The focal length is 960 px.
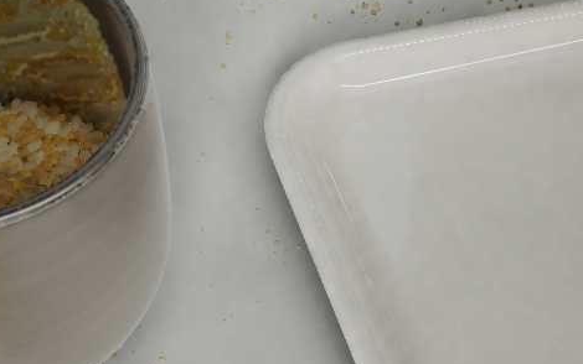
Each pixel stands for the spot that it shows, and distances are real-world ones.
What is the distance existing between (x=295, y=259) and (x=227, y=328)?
0.025m

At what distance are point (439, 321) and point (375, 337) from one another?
0.069 feet

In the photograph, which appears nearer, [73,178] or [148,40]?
[73,178]

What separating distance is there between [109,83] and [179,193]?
2.21 inches

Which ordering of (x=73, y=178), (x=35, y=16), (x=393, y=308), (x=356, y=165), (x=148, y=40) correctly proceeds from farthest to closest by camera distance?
(x=148, y=40), (x=356, y=165), (x=393, y=308), (x=35, y=16), (x=73, y=178)

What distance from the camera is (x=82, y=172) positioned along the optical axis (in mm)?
146

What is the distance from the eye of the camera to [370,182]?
245 mm

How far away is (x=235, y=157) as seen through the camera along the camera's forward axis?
0.249m

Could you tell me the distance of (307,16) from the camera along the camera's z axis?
0.283 m

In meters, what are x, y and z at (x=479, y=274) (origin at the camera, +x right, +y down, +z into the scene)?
(0.044, 0.022, 0.232)

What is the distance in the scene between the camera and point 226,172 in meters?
0.246

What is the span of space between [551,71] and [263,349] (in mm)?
119

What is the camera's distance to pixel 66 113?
20.7cm

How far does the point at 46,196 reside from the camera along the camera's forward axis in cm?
14.3

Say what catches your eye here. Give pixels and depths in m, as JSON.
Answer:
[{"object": "metal cup", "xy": [32, 26], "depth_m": 0.191}]

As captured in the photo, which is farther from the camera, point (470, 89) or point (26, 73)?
point (470, 89)

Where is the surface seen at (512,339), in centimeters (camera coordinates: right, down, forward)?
(5.0, 3.6, 22.2)

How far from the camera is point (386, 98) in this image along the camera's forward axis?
0.261m
